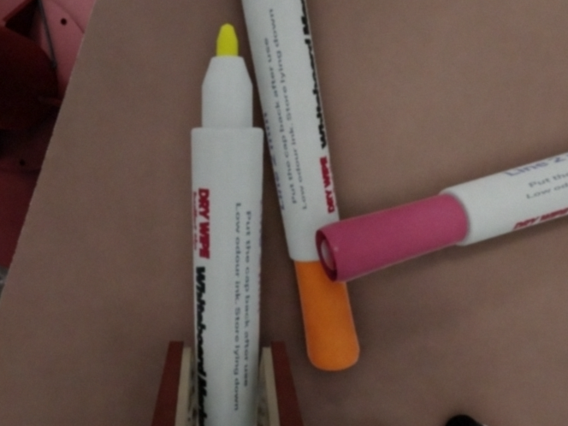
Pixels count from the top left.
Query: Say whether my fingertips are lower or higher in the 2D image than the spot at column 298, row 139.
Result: Lower.
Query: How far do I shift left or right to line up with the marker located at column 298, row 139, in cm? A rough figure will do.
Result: Right: 2 cm.
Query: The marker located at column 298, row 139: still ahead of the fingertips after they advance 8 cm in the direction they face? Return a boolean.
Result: False
